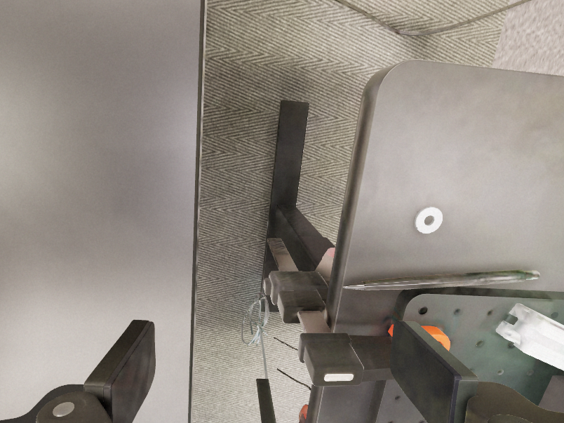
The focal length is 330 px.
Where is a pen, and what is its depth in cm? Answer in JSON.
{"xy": [450, 278], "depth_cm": 22.8}
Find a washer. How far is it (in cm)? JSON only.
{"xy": [419, 226], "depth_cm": 22.0}
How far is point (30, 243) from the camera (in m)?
0.227
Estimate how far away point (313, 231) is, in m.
0.698
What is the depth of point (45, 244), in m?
0.228
